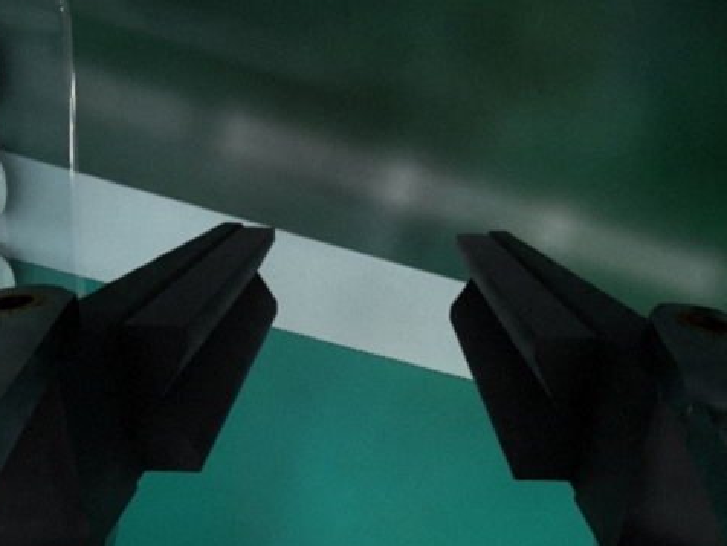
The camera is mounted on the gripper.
**Question:** Based on this photo, what's the distance between pixel <338, 263> and pixel <266, 130> in meters?
**Answer:** ~0.057 m

**Question:** Is pixel <617, 283> more than 0.1 m from where the picture was taken? (yes/no)
**Answer:** Yes

**Question:** What's the distance to pixel <368, 462> from the camera position in meters?
**Answer:** 0.212 m, roughly.

**Question:** Say how far pixel <271, 305> is from pixel <368, 462>. Report lengths in meters.
**Answer:** It's about 0.135 m.

**Question:** Along the viewing direction, how far away is pixel <271, 305> in meters?
**Answer:** Pixel <271, 305> sits about 0.107 m away.

**Question:** I'm wondering how far pixel <449, 35> is from pixel <213, 124>. Report lengths in meters.
**Answer:** Estimated: 0.090 m.

**Question:** Which one is farther, camera-wise: pixel <338, 263> or pixel <449, 35>?
**Answer:** Pixel <338, 263> lies farther out.

